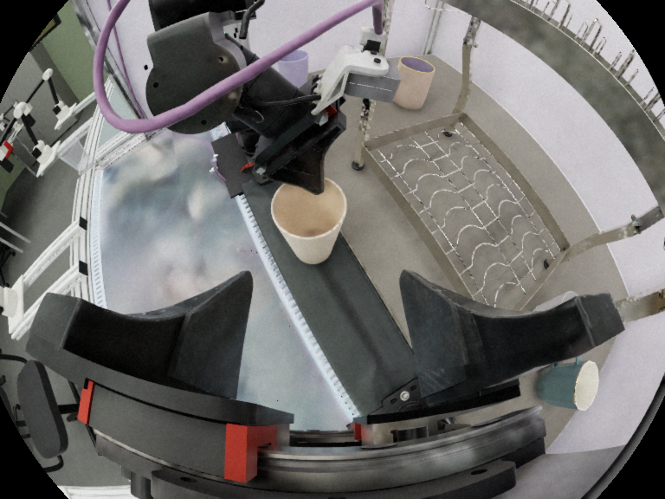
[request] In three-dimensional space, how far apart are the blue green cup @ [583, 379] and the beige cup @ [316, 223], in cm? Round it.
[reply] 56 cm
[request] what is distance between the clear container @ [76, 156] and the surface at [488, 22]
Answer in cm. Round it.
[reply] 96 cm
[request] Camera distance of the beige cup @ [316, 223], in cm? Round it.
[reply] 39 cm
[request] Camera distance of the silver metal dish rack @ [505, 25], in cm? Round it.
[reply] 10 cm
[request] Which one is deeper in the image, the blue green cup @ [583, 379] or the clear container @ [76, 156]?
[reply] the clear container
